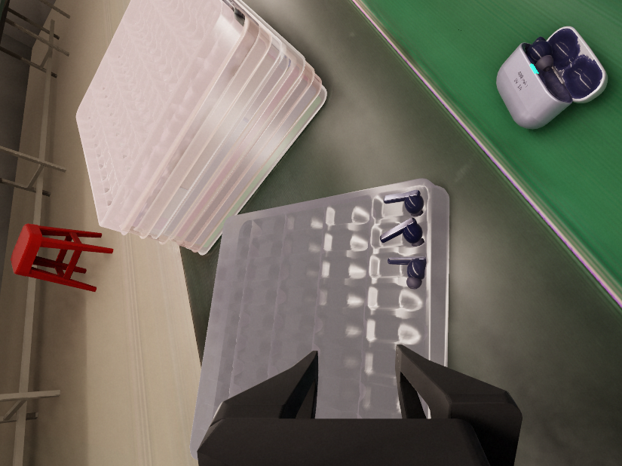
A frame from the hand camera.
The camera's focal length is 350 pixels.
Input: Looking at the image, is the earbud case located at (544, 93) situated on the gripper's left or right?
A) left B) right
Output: B
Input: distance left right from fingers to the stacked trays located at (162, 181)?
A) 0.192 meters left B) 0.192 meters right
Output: A
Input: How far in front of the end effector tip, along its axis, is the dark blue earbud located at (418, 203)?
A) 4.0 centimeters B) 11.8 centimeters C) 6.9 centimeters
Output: B
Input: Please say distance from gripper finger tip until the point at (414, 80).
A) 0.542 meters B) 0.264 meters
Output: B
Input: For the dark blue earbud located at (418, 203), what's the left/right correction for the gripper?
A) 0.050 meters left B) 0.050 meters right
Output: B
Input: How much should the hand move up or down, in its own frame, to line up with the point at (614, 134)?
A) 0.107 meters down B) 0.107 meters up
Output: B
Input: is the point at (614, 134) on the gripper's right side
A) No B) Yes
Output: B
